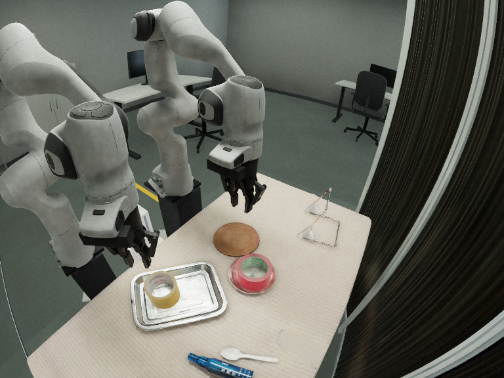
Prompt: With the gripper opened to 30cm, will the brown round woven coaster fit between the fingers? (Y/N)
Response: Y

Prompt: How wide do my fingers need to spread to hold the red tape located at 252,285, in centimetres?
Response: Roughly 9.8cm.

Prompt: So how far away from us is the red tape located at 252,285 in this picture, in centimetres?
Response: I'd say 61.9cm.

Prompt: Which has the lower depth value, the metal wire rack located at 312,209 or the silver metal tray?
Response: The silver metal tray, by the look of it.

